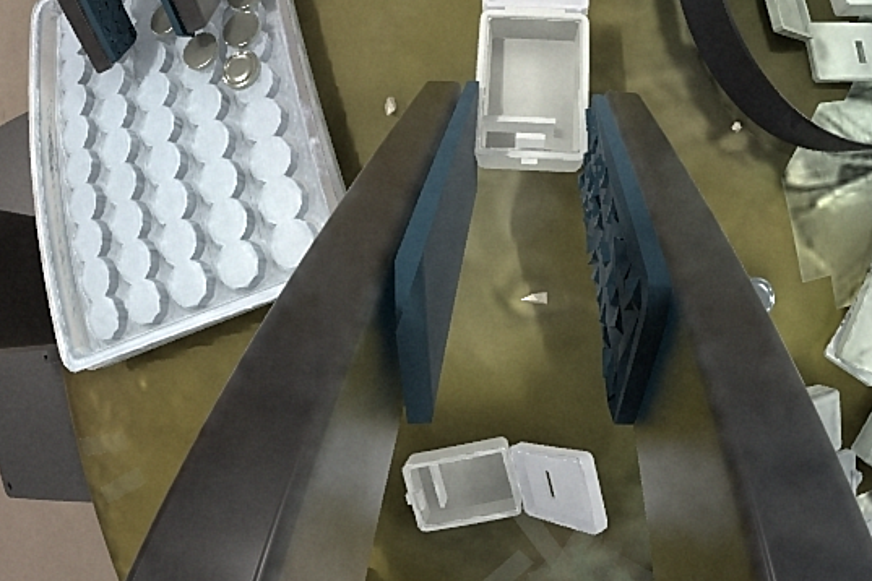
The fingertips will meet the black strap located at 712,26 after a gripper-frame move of 5 cm right, 1 cm up and 6 cm forward.
